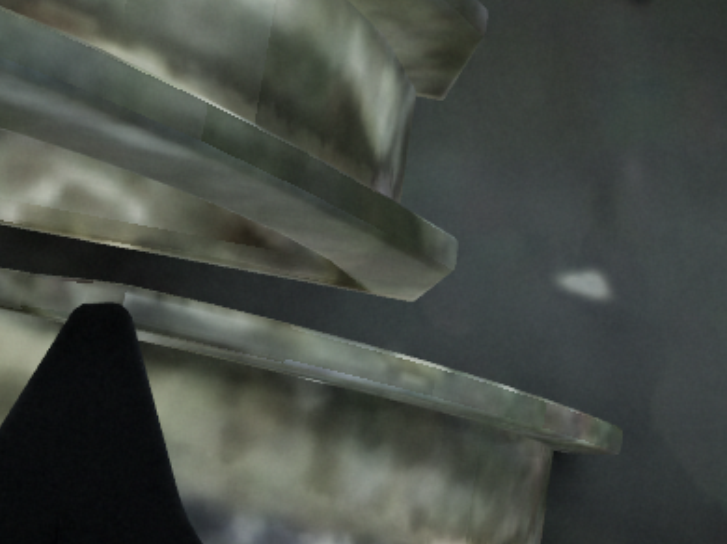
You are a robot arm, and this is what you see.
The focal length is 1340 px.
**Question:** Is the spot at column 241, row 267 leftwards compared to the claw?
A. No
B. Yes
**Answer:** A.

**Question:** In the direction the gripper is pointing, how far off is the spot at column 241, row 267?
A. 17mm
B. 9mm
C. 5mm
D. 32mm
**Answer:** D.

